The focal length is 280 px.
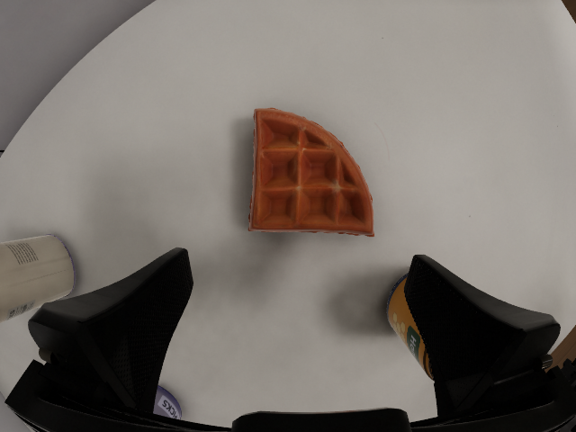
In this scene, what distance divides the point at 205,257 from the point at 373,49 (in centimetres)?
22.2

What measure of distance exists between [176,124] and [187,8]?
0.12 metres

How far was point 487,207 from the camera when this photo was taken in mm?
209

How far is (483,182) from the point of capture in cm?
20.7

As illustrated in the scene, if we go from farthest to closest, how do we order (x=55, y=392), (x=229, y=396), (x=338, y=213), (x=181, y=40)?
(x=229, y=396) > (x=181, y=40) > (x=338, y=213) > (x=55, y=392)

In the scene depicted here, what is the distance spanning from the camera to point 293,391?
0.23m

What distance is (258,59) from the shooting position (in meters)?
0.20

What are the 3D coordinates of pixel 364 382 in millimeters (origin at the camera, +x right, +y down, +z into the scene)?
(73, 158, 224)

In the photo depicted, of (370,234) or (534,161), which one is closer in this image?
(370,234)

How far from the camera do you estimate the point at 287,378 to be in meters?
0.22

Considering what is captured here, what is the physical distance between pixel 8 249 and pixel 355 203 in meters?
0.27

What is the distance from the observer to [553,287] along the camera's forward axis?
0.22m

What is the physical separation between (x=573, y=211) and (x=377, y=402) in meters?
0.32

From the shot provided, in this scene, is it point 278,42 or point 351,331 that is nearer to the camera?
point 278,42

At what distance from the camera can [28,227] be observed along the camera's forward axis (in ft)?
0.69

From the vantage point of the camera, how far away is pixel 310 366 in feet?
0.73

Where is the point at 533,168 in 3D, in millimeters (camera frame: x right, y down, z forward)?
(253, -49, 205)
